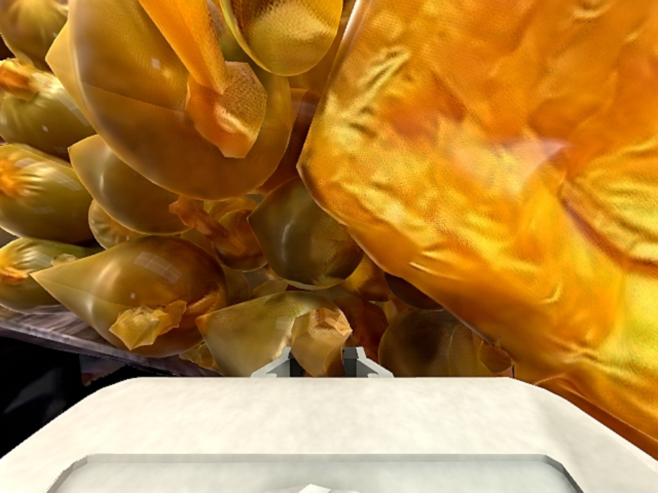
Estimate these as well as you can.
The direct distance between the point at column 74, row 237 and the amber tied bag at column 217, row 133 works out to 0.353 metres.
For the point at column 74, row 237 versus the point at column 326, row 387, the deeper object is the point at column 74, row 237.
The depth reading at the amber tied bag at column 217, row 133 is 0.104 metres.
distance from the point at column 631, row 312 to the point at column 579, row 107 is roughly 0.121 metres
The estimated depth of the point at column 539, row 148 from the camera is 0.129 metres.
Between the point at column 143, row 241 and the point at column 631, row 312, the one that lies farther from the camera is the point at column 143, row 241.
